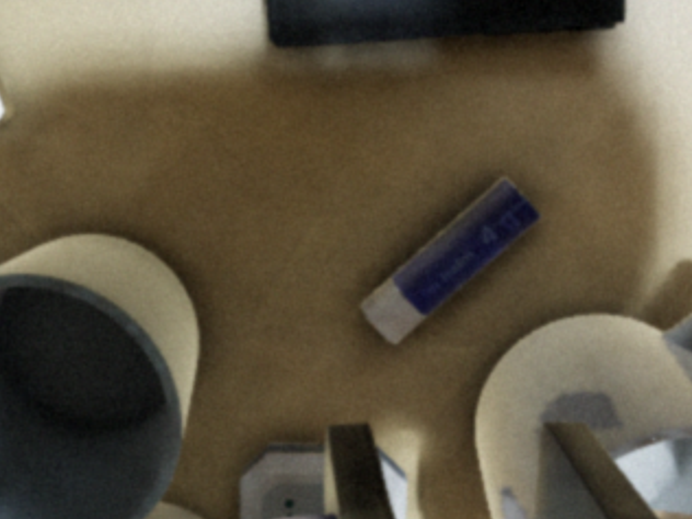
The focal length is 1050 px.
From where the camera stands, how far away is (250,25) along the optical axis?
35.9cm

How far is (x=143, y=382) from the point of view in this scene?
38.1 cm

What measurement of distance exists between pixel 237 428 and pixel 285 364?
0.103 ft

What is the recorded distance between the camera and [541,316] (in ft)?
1.259

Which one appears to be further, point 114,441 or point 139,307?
point 114,441

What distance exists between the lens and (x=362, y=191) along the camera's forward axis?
37.2cm

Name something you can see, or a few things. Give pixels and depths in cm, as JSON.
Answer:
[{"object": "grey mug", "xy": [7, 397], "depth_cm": 37.0}]

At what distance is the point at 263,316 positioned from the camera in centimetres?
38.2

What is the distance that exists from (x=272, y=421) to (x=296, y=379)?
1.9cm

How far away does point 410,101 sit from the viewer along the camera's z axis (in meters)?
0.366

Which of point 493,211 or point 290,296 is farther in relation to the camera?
point 290,296

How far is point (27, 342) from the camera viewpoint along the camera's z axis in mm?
376

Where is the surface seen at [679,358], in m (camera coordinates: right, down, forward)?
(0.099, 0.030, 0.322)

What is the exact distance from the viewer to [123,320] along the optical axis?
28.9 cm

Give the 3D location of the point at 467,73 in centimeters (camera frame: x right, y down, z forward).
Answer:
(4.1, -6.3, 36.4)

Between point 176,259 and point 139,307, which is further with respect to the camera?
point 176,259

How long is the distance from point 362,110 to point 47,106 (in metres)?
0.111

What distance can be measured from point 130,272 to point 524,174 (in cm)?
14.1
